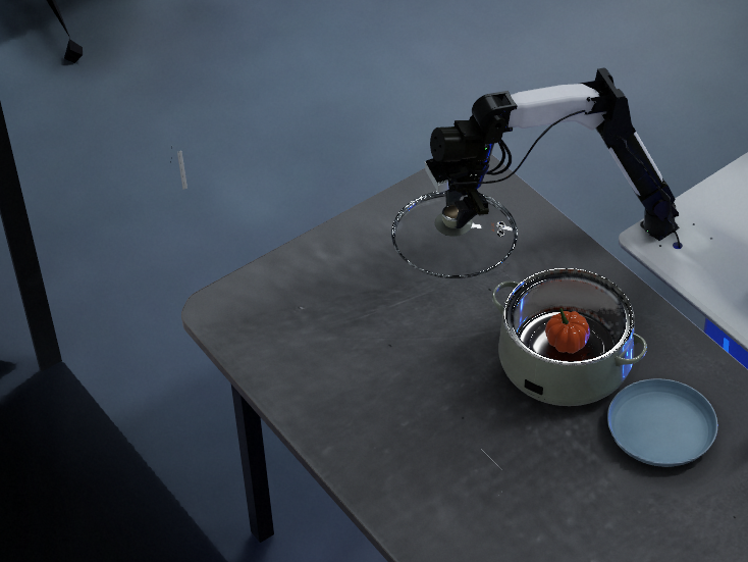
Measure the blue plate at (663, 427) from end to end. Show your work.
Physical size ≈ 19.6 cm
Opposite edges: (607, 422), (717, 422)
Size in pixels = 717 - 607 = 110 px
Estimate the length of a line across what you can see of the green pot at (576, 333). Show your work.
Physical size ≈ 25.6 cm
Opposite edges: (499, 355), (634, 318)
Size in pixels = √((634 - 499)² + (355 - 318)²) = 140 px
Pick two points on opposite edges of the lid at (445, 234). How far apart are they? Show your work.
Physical size ≈ 23.8 cm
Opposite edges: (391, 229), (516, 241)
Size in pixels = √((516 - 391)² + (241 - 229)²) = 126 px
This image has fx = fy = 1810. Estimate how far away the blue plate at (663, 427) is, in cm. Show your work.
Depth = focal length · physical size / size in pixels = 1810 · 19.6 / 110 = 322.5 cm
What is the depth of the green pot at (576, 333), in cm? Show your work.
Depth = focal length · physical size / size in pixels = 1810 · 25.6 / 140 = 331.0 cm
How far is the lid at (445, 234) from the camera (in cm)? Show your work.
Depth = focal length · physical size / size in pixels = 1810 · 23.8 / 126 = 341.9 cm
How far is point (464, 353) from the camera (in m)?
3.44
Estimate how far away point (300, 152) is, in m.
4.95
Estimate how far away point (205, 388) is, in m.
4.40
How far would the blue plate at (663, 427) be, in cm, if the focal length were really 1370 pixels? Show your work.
Depth = focal length · physical size / size in pixels = 1370 · 19.6 / 110 = 244.1 cm
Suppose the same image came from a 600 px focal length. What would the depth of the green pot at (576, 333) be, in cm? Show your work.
Depth = focal length · physical size / size in pixels = 600 · 25.6 / 140 = 109.7 cm
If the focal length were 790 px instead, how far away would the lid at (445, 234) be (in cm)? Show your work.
Depth = focal length · physical size / size in pixels = 790 · 23.8 / 126 = 149.2 cm
